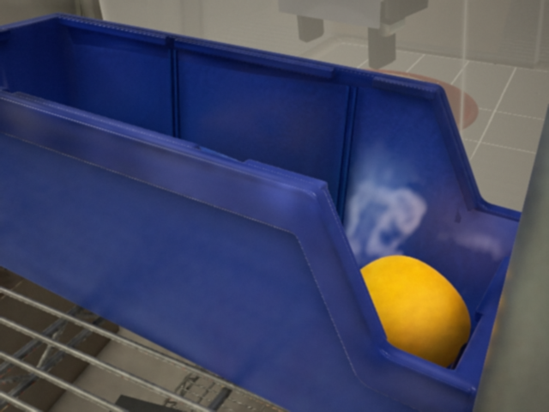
Tell me the distance from the camera to point x=252, y=180.

~0.228 m

How far off is point x=348, y=147 from whoever took this picture?

~0.351 m

Please estimate how far point x=111, y=51 lies from point x=27, y=251.

~0.151 m

Figure out whether point x=111, y=51 or point x=27, y=251 is nearer the camera.

Point x=27, y=251

Compute the depth of point x=468, y=207 in camera coordinates.

~0.328 m

What depth would a depth sensor at the camera report for point x=295, y=210?

~0.223 m

